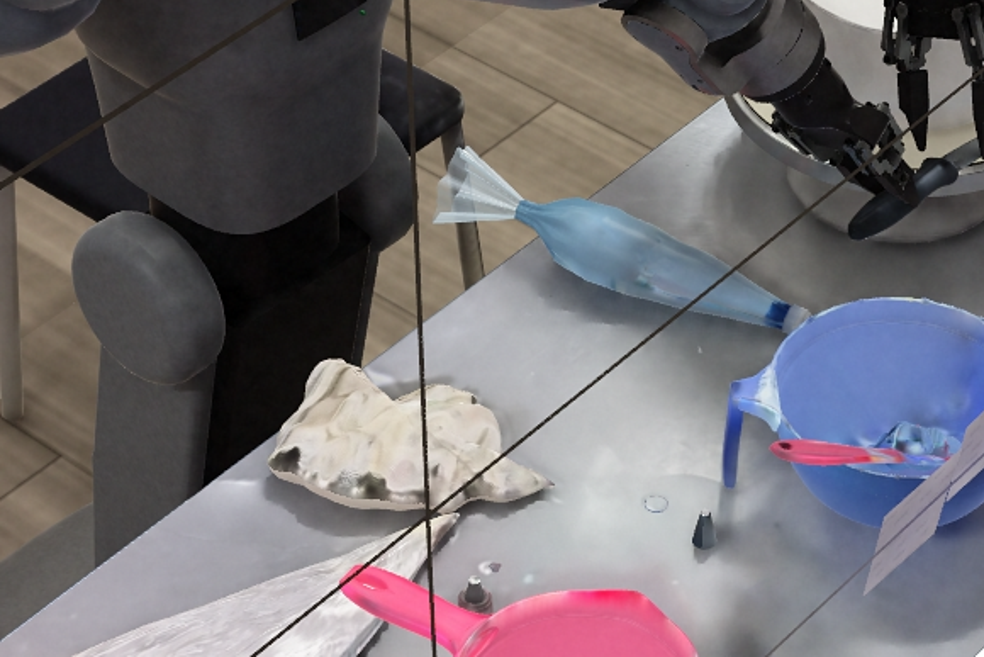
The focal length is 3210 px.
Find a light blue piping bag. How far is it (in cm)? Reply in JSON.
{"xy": [589, 243], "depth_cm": 252.3}
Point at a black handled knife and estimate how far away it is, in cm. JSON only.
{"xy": [944, 168], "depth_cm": 234.2}
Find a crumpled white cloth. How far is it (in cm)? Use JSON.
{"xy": [345, 467], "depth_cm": 235.2}
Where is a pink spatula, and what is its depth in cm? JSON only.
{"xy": [915, 447], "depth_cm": 234.5}
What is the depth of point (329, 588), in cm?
227.6
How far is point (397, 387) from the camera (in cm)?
247.0
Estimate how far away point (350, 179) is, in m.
2.52
